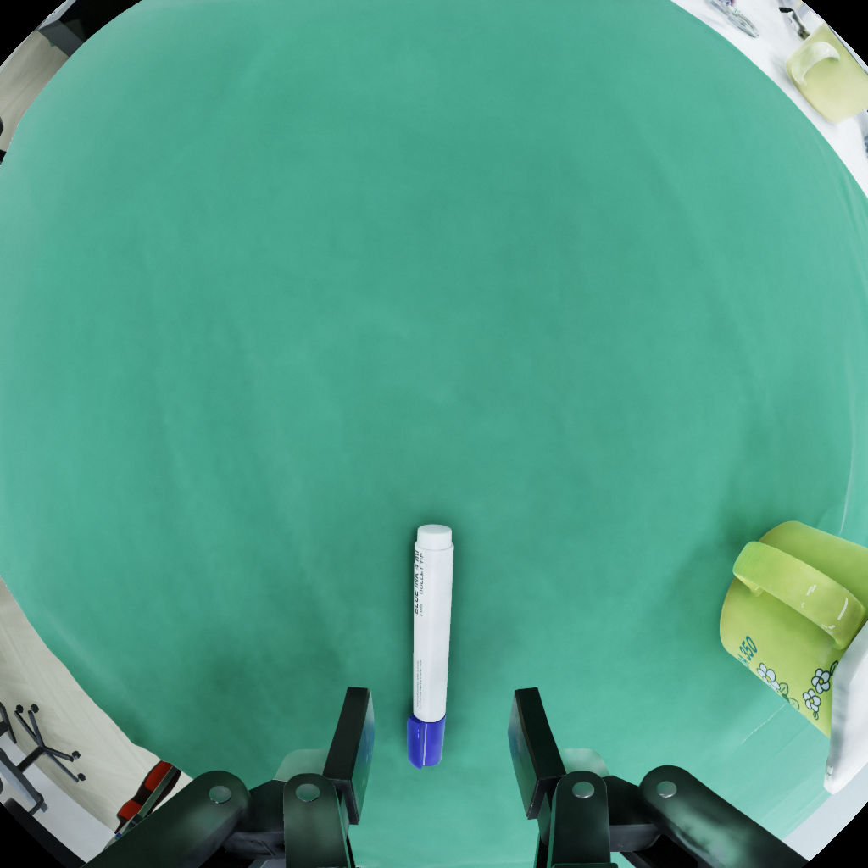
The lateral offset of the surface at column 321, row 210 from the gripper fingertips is 0.05 m to the left.
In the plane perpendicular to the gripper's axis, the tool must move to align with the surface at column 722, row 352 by 0.13 m to the right and 0.12 m up.
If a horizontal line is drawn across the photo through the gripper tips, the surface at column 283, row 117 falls above it.
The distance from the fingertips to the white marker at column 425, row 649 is 0.04 m.
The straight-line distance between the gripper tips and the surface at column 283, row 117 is 0.24 m.
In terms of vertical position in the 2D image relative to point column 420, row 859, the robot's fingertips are further up.
